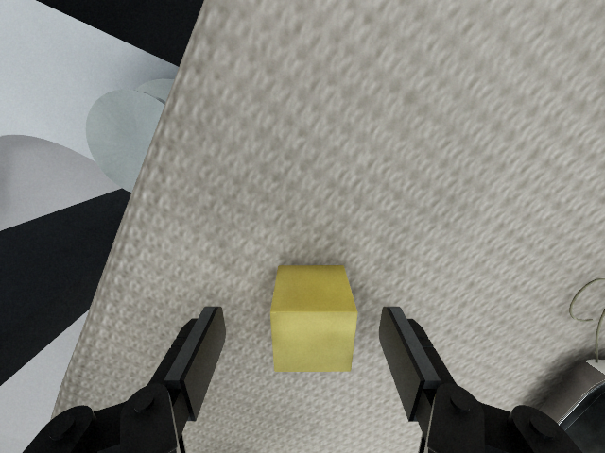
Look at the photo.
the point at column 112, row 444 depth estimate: 65 mm.
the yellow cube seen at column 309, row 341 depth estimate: 103 mm.
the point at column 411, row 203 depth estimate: 116 mm.
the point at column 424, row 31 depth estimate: 89 mm.
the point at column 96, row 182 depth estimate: 787 mm.
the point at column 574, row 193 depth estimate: 114 mm.
